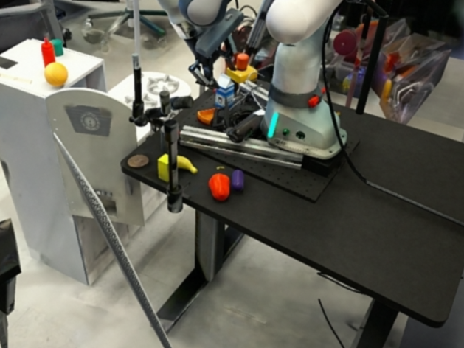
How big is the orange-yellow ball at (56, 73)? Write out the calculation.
Real size ~ 6.3 cm
Edges: (56, 62), (56, 86)
Apparent size = 86 - 62 = 24 px
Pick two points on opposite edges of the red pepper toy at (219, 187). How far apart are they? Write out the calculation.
Real size ~ 6.3 cm
Edges: (219, 174), (219, 199)
Apparent size = 199 - 174 = 25 px
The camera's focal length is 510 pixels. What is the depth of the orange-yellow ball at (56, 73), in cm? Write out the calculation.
Depth = focal length * real size / apparent size = 510 * 6.3 / 24 = 133.9 cm
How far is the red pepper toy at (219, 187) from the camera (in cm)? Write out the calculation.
Depth = focal length * real size / apparent size = 510 * 6.3 / 25 = 128.5 cm
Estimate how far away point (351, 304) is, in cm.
187.1
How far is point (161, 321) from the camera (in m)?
1.78
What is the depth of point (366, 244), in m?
1.15
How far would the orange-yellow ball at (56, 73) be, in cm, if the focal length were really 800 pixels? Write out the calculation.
Depth = focal length * real size / apparent size = 800 * 6.3 / 24 = 210.0 cm
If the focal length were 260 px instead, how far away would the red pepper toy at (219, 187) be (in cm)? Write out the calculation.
Depth = focal length * real size / apparent size = 260 * 6.3 / 25 = 65.5 cm
